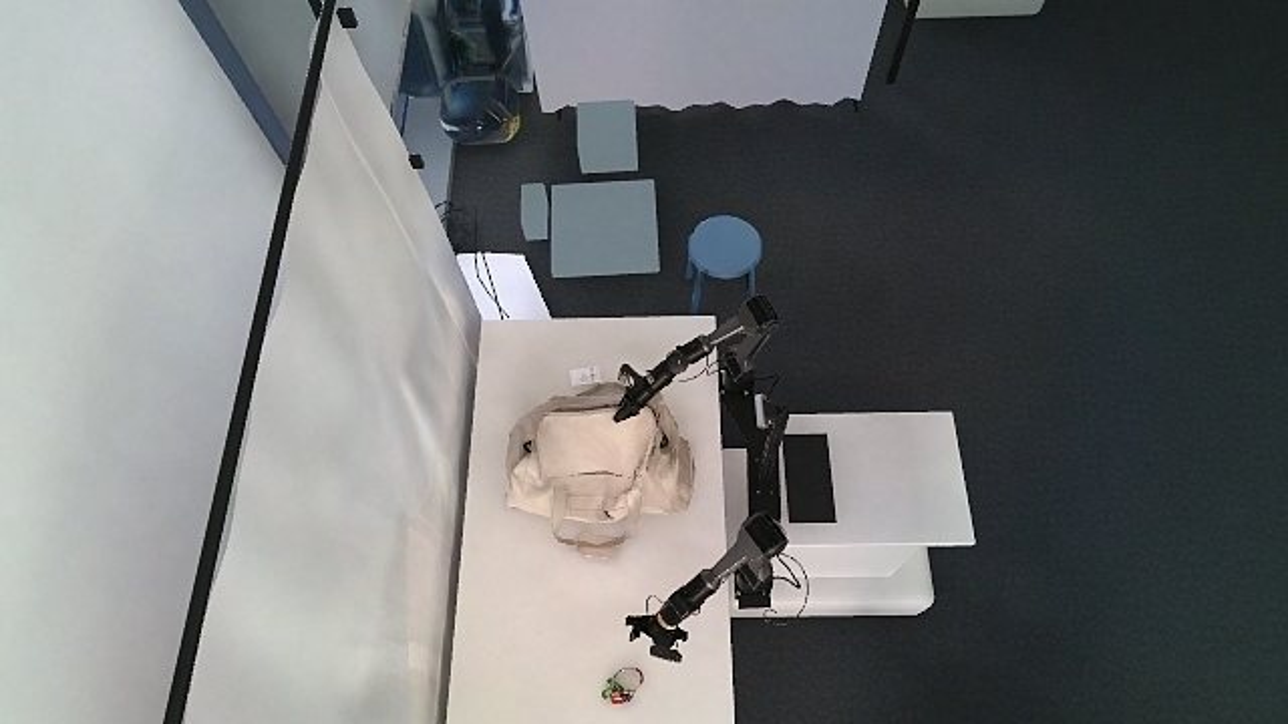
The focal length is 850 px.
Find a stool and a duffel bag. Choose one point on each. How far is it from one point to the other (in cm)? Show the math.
Stool: at (711, 240), depth ≈ 319.3 cm
Duffel bag: at (562, 453), depth ≈ 234.6 cm
Gap in the image plane ≈ 85.5 cm
Depth gap = 319.3 − 234.6 = 84.7 cm
Total distance = √(gap in the image plane² + depth gap²) = √(85.5² + 84.7²) = 120.4 cm
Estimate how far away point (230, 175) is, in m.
1.867
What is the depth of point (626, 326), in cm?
268.9
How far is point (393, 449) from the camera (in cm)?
193.9
